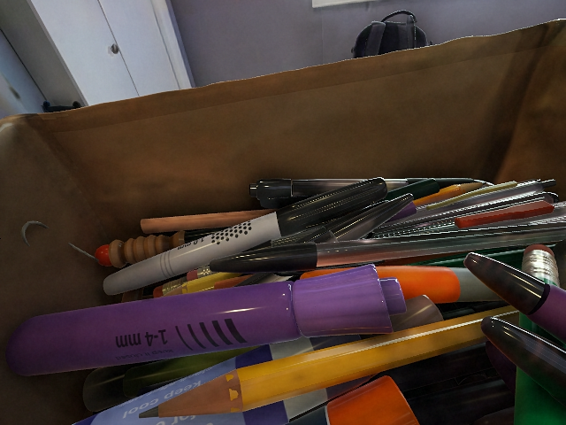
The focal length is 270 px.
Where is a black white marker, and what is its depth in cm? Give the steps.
Pixel: (124, 280)
Opposite edges: (103, 288), (387, 186)
Apparent size = sqrt((387 - 103)^2 + (288 - 186)^2) = 302 px
Physical size: about 13.5 cm
Distance from the camera = focal length * physical size / apparent size = 270 * 13.5 / 302 = 12.1 cm
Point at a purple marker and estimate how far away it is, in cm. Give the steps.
Pixel: (119, 329)
Opposite edges: (147, 299), (155, 360)
Apparent size = sqrt((155 - 147)^2 + (360 - 299)^2) = 62 px
Physical size: about 1.8 cm
Distance from the camera = focal length * physical size / apparent size = 270 * 1.8 / 62 = 7.8 cm
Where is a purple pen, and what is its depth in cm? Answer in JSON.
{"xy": [551, 307], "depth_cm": 5.6}
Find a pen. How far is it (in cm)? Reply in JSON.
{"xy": [544, 365], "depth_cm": 4.6}
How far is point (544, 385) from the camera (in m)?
0.048
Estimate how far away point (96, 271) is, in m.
0.131
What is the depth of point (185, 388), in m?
0.071
